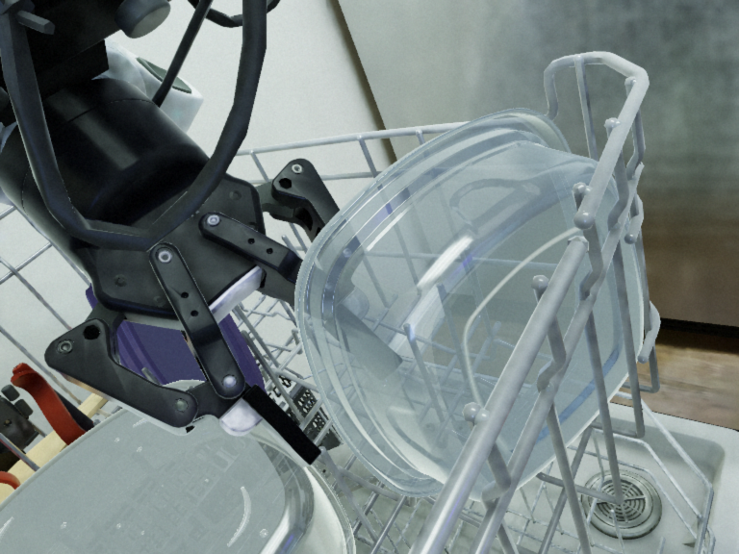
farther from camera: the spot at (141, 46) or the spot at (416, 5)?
spot at (416, 5)
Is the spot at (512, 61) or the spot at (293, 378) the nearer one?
spot at (293, 378)
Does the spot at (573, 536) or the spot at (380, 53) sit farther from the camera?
spot at (380, 53)
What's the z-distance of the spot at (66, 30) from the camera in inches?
6.9
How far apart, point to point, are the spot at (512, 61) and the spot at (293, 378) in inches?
23.7
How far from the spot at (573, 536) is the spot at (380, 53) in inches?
29.3
